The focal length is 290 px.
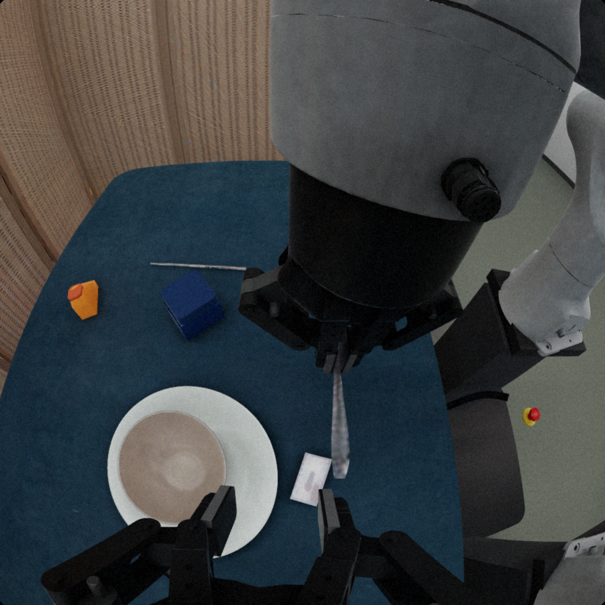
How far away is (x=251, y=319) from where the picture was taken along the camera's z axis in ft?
0.507

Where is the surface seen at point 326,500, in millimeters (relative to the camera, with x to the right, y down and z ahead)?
(11, 94, 117)

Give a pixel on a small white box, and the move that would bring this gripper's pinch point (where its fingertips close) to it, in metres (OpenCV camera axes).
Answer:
(316, 474), offset (0.030, 0.083, 0.157)

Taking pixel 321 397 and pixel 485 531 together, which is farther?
pixel 485 531

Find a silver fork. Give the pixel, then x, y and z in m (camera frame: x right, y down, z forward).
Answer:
(339, 407), at (0.027, 0.076, 0.203)

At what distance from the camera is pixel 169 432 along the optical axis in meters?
0.286

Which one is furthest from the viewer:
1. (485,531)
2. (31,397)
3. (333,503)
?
(485,531)

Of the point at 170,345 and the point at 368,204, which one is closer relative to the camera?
the point at 368,204

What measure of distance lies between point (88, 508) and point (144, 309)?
30.5 centimetres

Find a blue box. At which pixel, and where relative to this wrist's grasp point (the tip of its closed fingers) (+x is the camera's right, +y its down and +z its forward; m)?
(192, 306), offset (-0.126, -0.101, 0.229)

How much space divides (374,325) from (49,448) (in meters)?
0.450

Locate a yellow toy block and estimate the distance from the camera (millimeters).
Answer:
[80, 300], 363 millimeters

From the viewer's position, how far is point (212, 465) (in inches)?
10.86

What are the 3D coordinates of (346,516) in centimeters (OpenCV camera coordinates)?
(2.0, 9.7, 10.7)

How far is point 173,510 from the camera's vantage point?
230 mm

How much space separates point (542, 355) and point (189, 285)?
1.849 feet

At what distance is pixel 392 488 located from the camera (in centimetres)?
28.2

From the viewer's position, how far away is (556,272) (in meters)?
0.310

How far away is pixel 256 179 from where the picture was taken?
627mm

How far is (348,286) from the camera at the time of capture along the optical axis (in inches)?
3.84

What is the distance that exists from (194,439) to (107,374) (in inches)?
6.76
